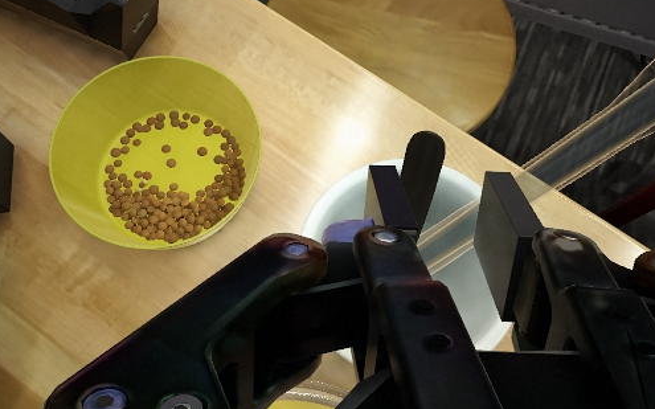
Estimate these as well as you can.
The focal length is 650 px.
Q: How far away does the small brown balls at pixel 208,125 sit from the point where this was shot in metres? Answer in a sentence.
A: The depth of the small brown balls at pixel 208,125 is 0.419 m.
Q: From where this photo was taken, how far away is the yellow bowl at pixel 144,95 in metres? Answer in a sentence.
A: The distance from the camera to the yellow bowl at pixel 144,95 is 0.409 m.
Q: How far is pixel 31,151 from where the picture was taken in metres? Answer in a sentence.
A: From the look of it, pixel 31,151 is 0.415 m from the camera.
Q: From the camera, how far is pixel 340,102 in metres? Answer in a sentence.
A: The distance between the lens and pixel 340,102 is 0.432 m.
Q: I want to know how far pixel 119,31 is from the camera. Report lengths in metres. Answer in a sentence.
A: The distance from the camera to pixel 119,31 is 0.398 m.
Q: Find out if pixel 492,129 is farther than 0.7 m from the camera
Return a boolean.
A: True
Q: Of pixel 424,68 and pixel 150,174, which has the smaller depth? Answer in a sentence.
A: Between pixel 424,68 and pixel 150,174, the lens is nearest to pixel 150,174.
Q: Give me the range from the camera to pixel 230,205. Report lengths in metres. Answer in a sentence.
A: Pixel 230,205 sits 0.398 m from the camera.
